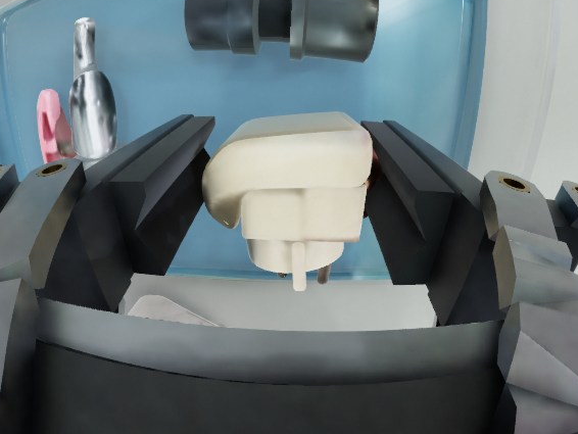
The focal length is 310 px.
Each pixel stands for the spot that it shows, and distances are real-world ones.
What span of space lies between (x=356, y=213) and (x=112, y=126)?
99 mm

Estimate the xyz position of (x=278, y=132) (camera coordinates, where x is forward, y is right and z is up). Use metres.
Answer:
(0.081, -0.003, 0.022)

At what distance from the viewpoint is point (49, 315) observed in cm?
2.3

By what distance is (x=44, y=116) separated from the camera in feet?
0.363

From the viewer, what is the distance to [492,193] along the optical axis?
0.037 m

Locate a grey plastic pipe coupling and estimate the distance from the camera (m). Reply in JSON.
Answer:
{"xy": [242, 8], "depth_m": 0.078}

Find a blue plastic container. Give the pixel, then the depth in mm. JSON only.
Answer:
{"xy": [272, 276], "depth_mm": 166}

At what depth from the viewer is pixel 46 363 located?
0.018m

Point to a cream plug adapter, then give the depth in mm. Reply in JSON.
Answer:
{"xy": [319, 160], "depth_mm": 82}

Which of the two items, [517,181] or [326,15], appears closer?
[517,181]

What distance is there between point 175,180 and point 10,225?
0.053 m

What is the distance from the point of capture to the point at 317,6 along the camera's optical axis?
3.05 inches

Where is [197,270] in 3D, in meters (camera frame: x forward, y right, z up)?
(0.168, -0.051, -0.029)

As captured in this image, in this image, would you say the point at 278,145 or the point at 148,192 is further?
the point at 278,145

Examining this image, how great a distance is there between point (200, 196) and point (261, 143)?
0.024 metres

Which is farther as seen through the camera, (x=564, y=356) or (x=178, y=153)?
(x=178, y=153)

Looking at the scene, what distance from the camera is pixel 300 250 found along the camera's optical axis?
95 millimetres

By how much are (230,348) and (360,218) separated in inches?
2.94

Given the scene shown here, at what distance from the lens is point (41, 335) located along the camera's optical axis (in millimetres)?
21

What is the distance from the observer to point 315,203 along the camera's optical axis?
9.0 cm
